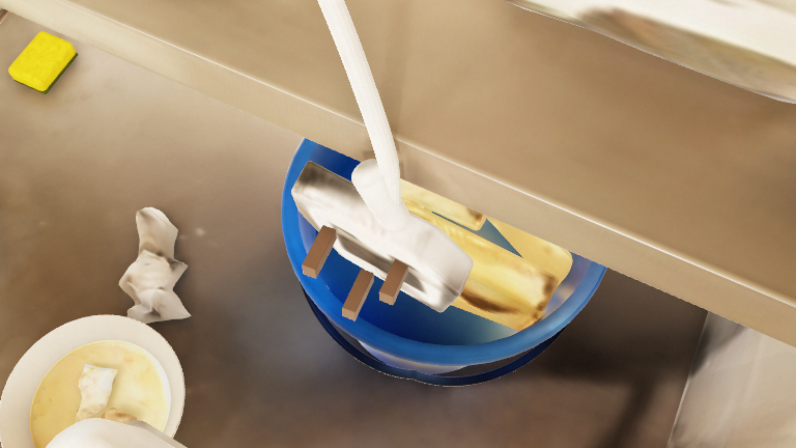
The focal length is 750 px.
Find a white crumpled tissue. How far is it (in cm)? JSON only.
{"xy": [147, 290], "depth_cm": 80.1}
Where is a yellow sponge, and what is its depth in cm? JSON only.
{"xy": [50, 61], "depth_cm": 93.6}
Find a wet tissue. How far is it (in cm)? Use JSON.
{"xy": [93, 383], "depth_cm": 73.6}
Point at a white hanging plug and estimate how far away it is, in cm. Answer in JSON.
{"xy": [411, 267], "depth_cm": 27.7}
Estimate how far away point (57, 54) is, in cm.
94.1
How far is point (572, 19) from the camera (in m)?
0.258
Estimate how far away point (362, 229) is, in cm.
27.5
